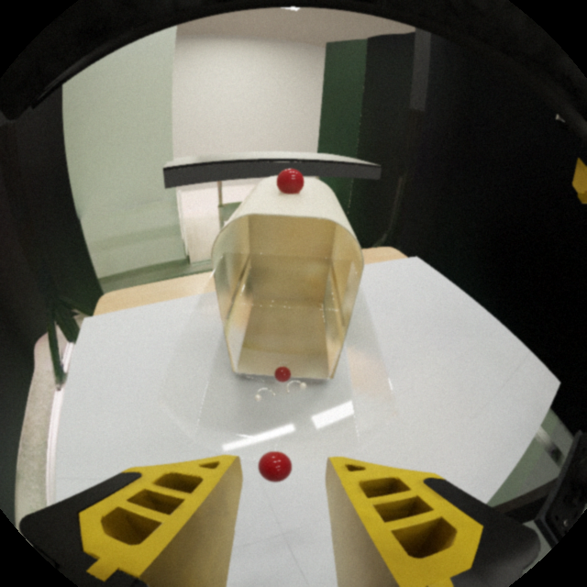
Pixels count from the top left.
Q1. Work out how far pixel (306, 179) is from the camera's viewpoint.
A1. approximately 28.1 centimeters

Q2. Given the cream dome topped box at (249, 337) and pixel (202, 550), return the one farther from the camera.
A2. the cream dome topped box at (249, 337)

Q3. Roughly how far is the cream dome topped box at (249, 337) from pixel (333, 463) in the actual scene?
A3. approximately 16.0 centimeters

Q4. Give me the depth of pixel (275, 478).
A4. approximately 9.6 centimeters

